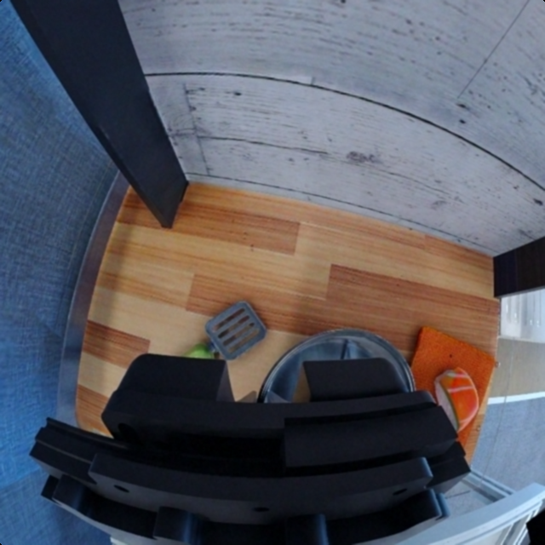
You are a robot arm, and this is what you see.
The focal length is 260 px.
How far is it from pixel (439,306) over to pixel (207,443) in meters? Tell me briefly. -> Going straight from pixel (439,306) to pixel (207,443) covers 0.236 m.
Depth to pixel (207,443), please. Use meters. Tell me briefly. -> The z-distance from the camera to pixel (207,443) is 0.039 m.
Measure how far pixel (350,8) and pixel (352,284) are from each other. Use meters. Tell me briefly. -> The distance from pixel (350,8) to pixel (352,284) is 0.187 m.
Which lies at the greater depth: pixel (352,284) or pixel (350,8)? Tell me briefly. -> Of pixel (352,284) and pixel (350,8), the more distant from the viewpoint is pixel (352,284).
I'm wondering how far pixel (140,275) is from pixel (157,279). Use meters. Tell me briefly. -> Going straight from pixel (157,279) to pixel (140,275) covers 0.016 m.
